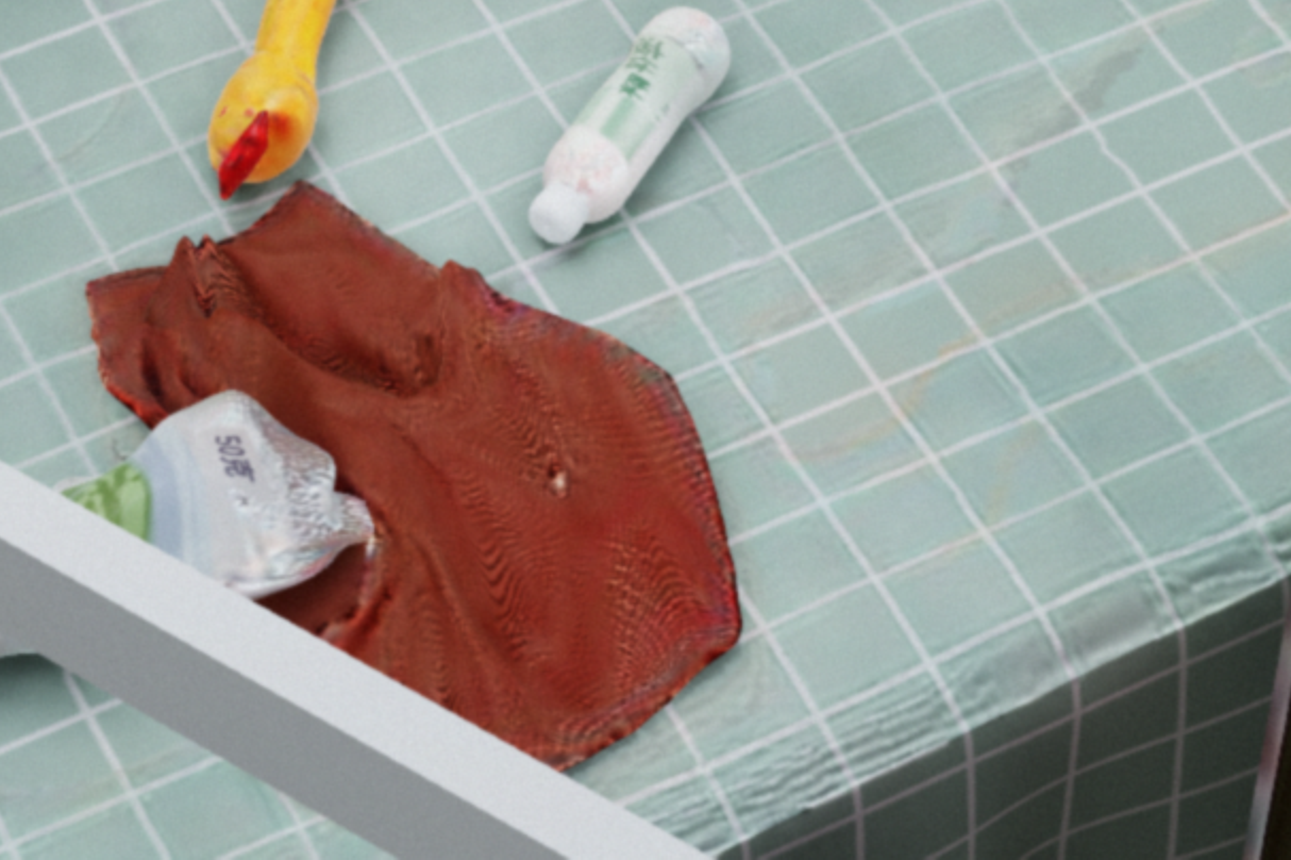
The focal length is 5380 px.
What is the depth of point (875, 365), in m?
2.077
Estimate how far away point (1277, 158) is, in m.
2.154
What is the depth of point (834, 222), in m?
2.127
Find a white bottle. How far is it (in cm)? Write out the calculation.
Location: (611, 167)
Opposite edges: (604, 83), (669, 137)
Span in pixels = √((669 − 604)² + (137 − 83)²) = 85 px
Actual span ≈ 3.4 cm
Distance from the camera = focal length × actual span ÷ span in pixels = 5380 × 3.4 ÷ 85 = 215.2 cm
